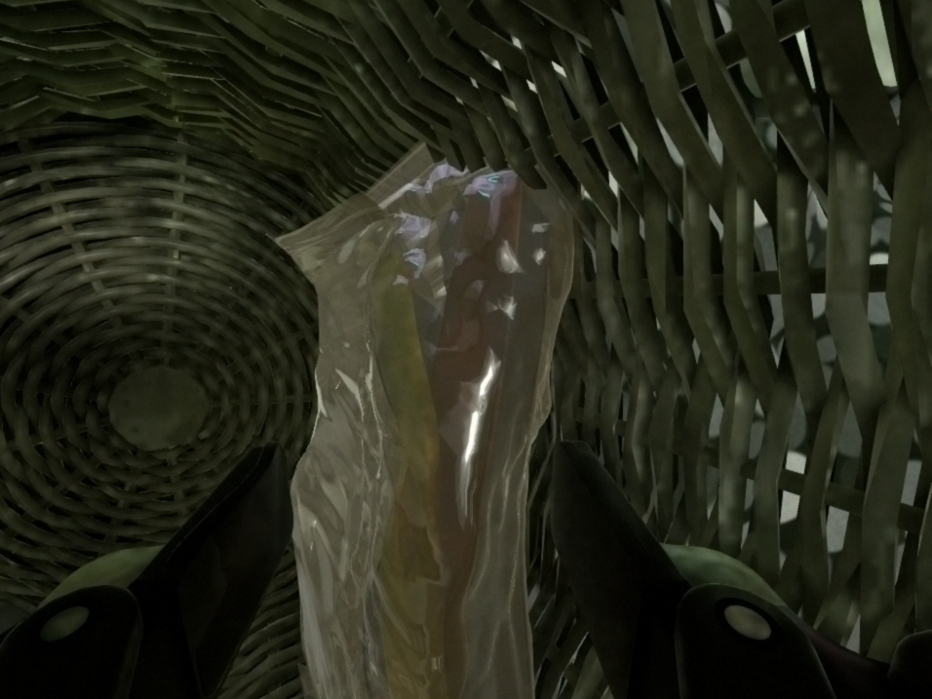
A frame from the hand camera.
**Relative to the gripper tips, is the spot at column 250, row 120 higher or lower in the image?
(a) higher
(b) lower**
(a)

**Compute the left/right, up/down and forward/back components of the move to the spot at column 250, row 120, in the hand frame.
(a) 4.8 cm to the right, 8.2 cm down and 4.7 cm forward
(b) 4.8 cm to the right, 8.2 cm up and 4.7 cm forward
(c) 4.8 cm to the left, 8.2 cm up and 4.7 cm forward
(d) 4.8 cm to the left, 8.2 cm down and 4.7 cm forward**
(c)

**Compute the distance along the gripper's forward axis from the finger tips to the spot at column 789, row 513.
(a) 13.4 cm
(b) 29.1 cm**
(a)

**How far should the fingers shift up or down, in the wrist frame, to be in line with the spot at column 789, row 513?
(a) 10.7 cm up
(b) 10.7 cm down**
(b)

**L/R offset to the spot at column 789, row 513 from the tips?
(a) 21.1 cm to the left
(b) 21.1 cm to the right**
(b)

